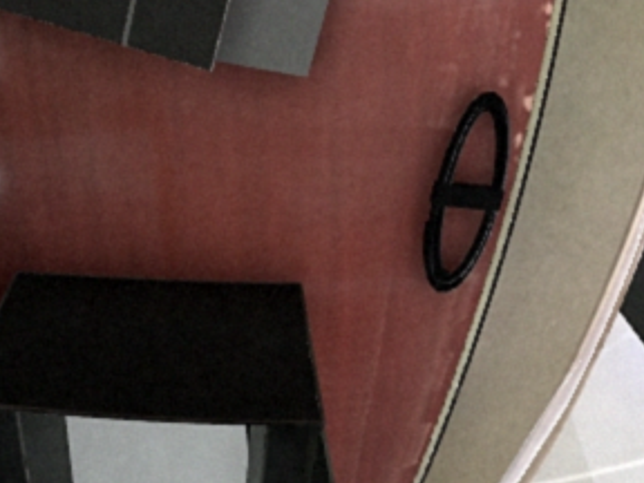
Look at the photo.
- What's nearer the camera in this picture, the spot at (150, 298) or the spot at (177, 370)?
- The spot at (177, 370).
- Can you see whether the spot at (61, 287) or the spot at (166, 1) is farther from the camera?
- The spot at (61, 287).
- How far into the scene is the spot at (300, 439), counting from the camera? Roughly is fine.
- 0.19 meters.
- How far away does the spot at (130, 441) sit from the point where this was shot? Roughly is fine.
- 0.25 meters.
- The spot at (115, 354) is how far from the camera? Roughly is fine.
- 0.19 meters.
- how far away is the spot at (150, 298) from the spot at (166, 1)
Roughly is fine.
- 0.09 meters.
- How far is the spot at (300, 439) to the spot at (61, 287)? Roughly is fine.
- 0.09 meters.
